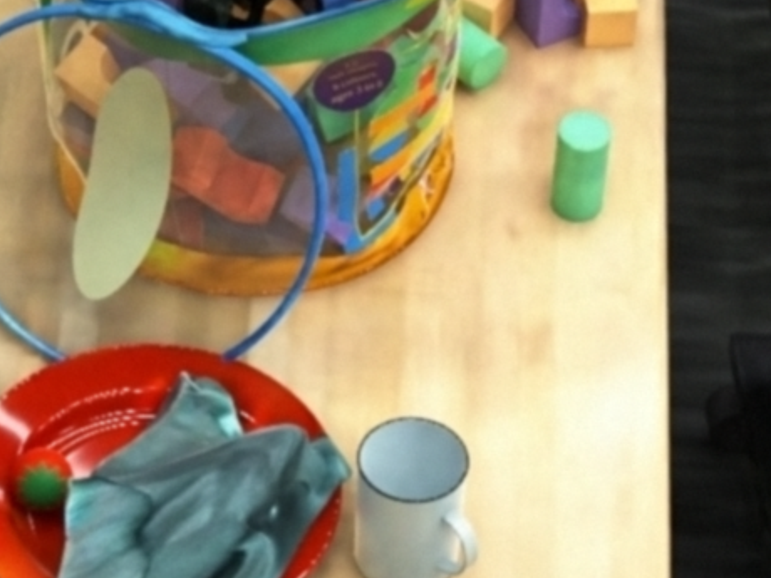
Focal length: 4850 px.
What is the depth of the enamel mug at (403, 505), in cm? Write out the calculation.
True span ≈ 6.9 cm
Opposite edges: (357, 505), (462, 505)
Span in the image = 462 - 357 = 105 px
Distance = focal length * true span / span in the image = 4850 * 6.9 / 105 = 318.7 cm
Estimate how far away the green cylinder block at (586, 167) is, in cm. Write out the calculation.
True span ≈ 3.7 cm
Opposite edges: (555, 163), (606, 170)
Span in the image = sqrt((606 - 555)^2 + (170 - 163)^2) = 51 px
Distance = focal length * true span / span in the image = 4850 * 3.7 / 51 = 351.9 cm
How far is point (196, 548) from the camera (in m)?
3.122
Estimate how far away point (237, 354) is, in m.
3.288
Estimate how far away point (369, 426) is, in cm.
330.3
